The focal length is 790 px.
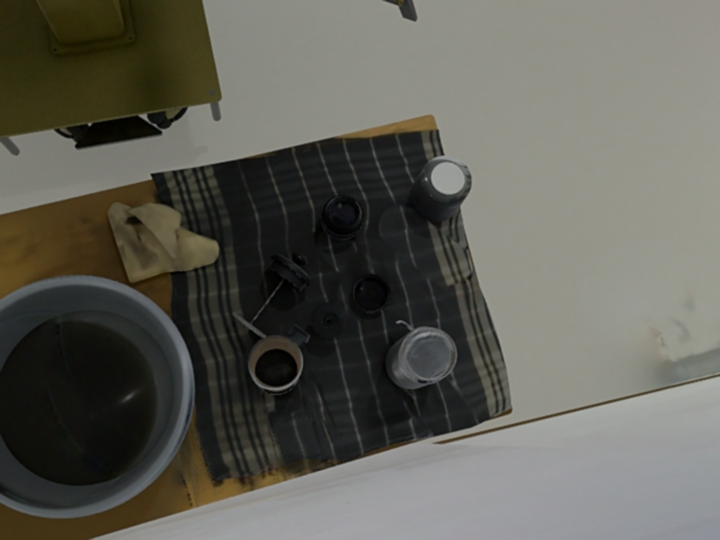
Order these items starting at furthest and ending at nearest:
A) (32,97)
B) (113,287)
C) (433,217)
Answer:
(32,97) → (433,217) → (113,287)

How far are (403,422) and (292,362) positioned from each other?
7.48 inches

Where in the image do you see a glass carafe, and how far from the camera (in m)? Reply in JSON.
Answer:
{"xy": [277, 364], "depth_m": 1.184}

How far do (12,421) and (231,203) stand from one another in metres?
0.440

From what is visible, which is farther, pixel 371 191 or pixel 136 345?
pixel 371 191

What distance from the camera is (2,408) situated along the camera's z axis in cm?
109.9

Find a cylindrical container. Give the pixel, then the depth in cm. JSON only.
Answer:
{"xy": [423, 357], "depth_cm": 107.8}

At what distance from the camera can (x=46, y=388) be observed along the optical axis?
1.110 m

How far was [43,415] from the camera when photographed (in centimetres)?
110.2

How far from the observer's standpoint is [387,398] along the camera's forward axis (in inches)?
47.23

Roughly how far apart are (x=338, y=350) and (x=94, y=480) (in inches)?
15.36

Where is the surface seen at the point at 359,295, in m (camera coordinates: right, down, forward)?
(-0.001, 0.040, 1.224)

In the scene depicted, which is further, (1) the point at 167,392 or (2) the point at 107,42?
(2) the point at 107,42

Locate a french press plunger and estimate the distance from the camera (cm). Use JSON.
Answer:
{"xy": [284, 269], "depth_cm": 115.6}

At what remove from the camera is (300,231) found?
4.064ft

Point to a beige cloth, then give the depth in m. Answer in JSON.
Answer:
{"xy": [141, 236], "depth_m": 1.201}

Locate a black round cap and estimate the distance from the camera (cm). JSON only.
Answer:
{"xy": [367, 287], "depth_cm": 122.8}

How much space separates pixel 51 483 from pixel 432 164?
70.4 centimetres

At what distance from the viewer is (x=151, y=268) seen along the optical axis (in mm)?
1192

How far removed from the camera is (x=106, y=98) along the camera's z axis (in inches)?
67.67

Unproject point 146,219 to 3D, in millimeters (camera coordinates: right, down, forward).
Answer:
(-317, -75, 1183)

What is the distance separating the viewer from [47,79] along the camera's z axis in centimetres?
171.5
